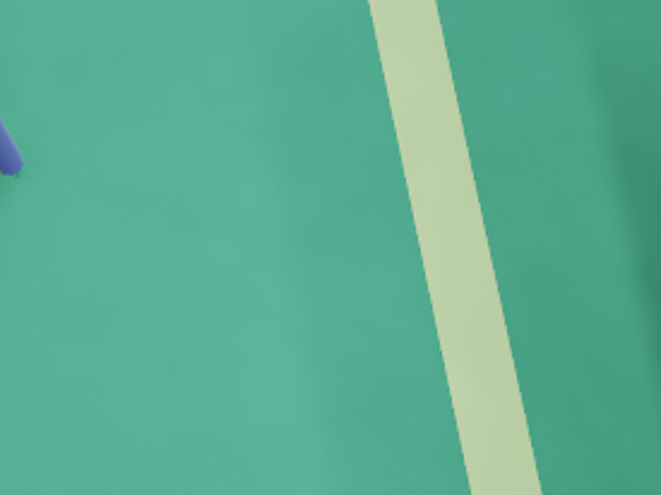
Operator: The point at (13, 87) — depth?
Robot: Depth: 5.02m.
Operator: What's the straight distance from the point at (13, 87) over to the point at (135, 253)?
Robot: Somewhere around 0.24m.
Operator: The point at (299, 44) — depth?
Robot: Close to 5.01m.
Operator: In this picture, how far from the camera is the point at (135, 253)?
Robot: 4.92m.
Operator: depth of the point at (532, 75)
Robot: I'd say 4.96m.
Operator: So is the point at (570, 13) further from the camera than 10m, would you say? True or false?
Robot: false
